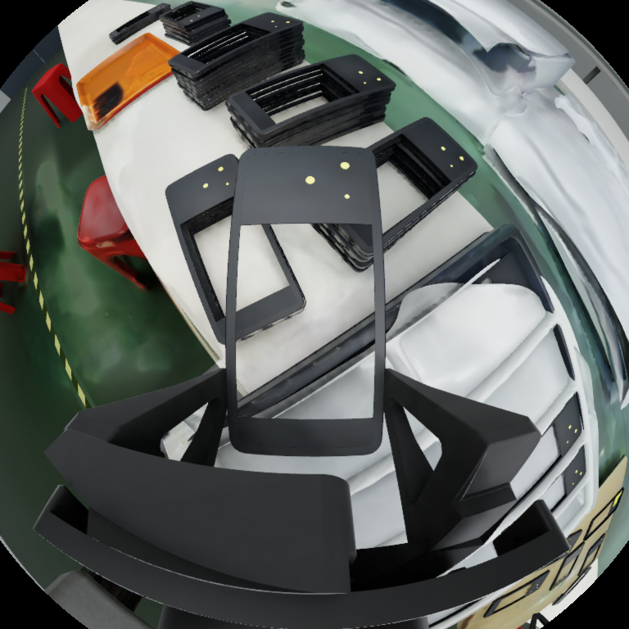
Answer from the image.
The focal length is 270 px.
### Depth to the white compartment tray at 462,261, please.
around 0.198 m

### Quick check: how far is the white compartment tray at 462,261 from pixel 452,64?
around 0.339 m

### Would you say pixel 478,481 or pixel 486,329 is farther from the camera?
pixel 486,329

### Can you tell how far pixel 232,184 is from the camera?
around 0.207 m

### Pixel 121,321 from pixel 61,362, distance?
around 0.513 m

